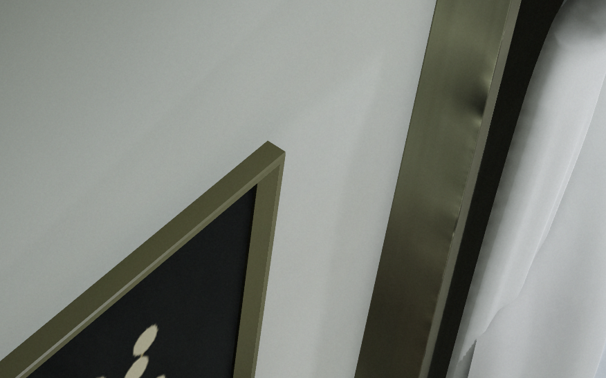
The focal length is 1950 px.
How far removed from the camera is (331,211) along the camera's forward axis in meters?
1.814

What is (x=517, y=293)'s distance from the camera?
1993 millimetres

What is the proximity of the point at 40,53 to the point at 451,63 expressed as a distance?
2.025 ft

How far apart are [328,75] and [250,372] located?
1.037 feet

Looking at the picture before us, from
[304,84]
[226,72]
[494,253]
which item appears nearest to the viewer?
[226,72]

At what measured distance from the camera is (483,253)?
195.0 centimetres

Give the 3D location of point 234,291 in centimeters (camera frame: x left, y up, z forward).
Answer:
(6.0, -8.9, 170.0)

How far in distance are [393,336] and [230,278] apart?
41.4cm

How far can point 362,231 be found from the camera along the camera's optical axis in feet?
6.270

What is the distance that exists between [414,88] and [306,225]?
168mm

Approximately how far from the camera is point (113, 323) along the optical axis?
5.023 ft

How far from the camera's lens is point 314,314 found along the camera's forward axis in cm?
192.2

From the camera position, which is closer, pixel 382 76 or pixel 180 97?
pixel 180 97

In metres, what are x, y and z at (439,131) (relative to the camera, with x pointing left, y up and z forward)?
(-0.129, 0.054, 1.843)

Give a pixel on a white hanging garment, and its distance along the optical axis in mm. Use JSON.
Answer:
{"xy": [533, 309], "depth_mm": 2021}

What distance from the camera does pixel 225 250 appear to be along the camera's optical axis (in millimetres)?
1637

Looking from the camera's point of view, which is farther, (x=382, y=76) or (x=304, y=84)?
(x=382, y=76)

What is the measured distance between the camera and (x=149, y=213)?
1.502 meters
